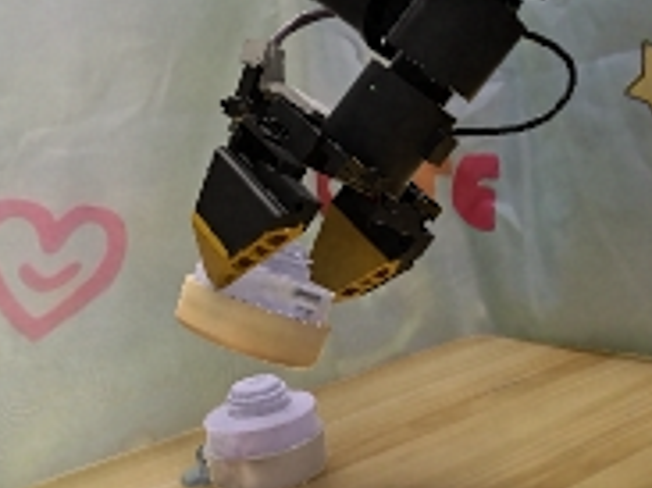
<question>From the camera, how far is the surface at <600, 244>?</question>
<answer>approx. 65.7 centimeters</answer>
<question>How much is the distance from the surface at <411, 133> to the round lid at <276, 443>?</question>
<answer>approx. 24.2 centimeters</answer>
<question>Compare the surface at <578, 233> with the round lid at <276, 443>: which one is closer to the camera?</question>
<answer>the round lid at <276, 443></answer>
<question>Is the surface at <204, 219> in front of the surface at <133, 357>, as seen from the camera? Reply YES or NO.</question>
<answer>YES</answer>
